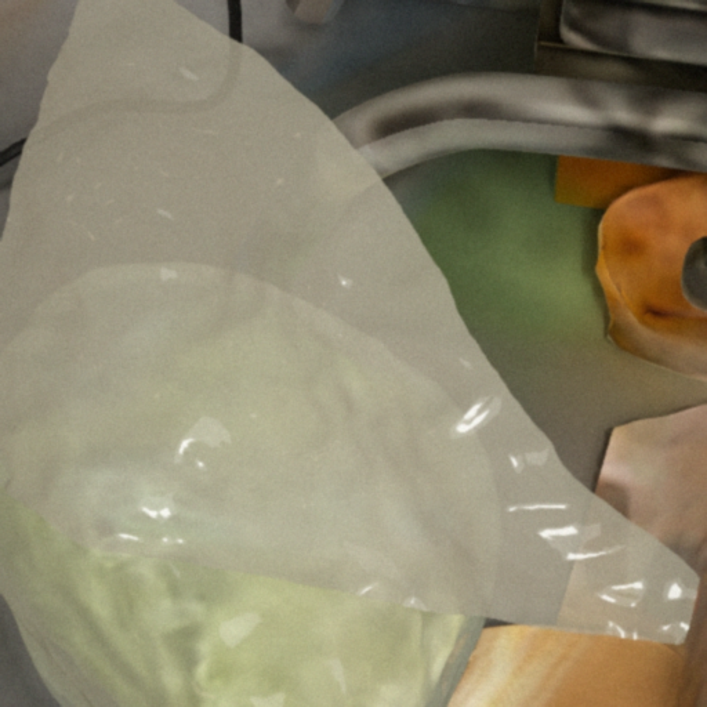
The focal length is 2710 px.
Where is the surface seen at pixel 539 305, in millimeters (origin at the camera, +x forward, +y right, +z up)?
(1187, 81, 21)

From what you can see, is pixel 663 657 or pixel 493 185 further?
pixel 493 185

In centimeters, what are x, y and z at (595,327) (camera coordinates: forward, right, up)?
(118.1, 10.6, 1.1)

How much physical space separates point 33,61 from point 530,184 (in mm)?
240

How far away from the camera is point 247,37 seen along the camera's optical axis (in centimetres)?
126.7

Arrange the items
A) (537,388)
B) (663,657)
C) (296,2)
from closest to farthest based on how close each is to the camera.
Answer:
1. (663,657)
2. (537,388)
3. (296,2)

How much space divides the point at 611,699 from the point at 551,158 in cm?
27.8

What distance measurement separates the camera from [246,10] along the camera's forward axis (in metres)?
1.276

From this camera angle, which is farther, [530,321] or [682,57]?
[530,321]

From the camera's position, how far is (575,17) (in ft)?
3.194

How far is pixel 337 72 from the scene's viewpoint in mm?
1256

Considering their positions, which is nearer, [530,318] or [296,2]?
[530,318]

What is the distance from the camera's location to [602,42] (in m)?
0.983

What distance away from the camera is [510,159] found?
1229 millimetres

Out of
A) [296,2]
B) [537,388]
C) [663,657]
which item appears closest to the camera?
[663,657]

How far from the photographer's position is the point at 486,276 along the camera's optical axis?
1195 mm

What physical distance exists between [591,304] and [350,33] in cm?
18.5

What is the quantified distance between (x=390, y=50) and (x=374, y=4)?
28 millimetres

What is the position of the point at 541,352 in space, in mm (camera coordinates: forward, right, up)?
(1174, 82, 0)

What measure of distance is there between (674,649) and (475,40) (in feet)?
1.082

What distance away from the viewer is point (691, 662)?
1068mm

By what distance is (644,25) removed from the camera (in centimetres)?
97.1

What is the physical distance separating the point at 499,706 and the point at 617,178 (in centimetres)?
25.6
